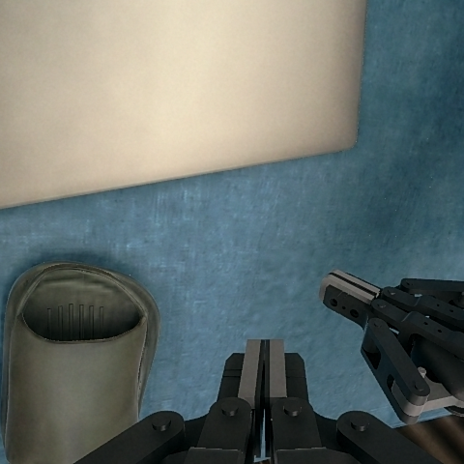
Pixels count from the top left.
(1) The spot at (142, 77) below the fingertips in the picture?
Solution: no
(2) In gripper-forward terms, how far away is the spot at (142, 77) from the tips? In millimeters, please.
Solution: 157
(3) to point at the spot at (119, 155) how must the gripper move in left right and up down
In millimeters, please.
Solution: left: 99, up: 57
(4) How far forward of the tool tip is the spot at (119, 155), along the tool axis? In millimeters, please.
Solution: 159
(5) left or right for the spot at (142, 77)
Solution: left
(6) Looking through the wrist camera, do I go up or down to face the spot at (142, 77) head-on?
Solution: up
